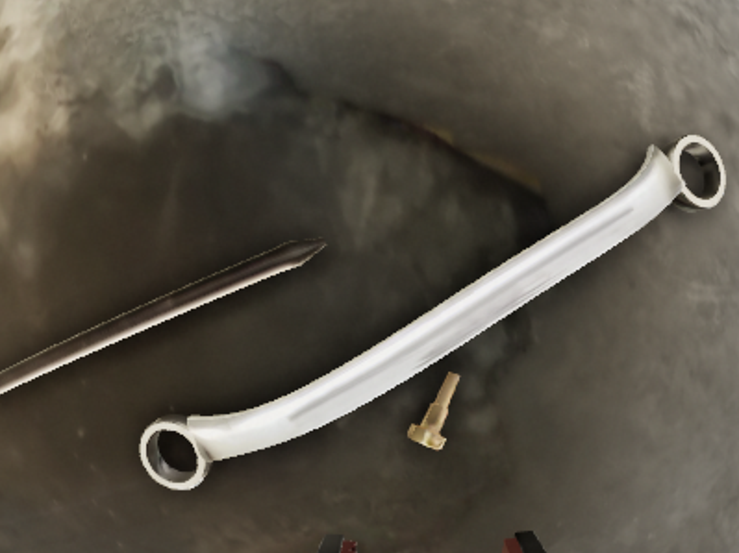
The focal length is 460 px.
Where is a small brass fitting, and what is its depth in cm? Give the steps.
Pixel: (428, 437)
Edge pixels: (422, 443), (457, 374)
Size in pixels = √((457 - 422)² + (443 - 374)²) = 77 px
Real size ≈ 2.5 cm
Depth = focal length · real size / size in pixels = 460 · 2.5 / 77 = 14.9 cm
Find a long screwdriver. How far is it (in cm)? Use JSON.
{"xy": [12, 376], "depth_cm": 12.2}
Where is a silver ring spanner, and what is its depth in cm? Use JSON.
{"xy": [282, 424], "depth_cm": 13.0}
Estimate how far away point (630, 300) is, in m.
0.158
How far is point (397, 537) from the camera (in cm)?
14.9
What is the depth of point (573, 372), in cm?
15.5
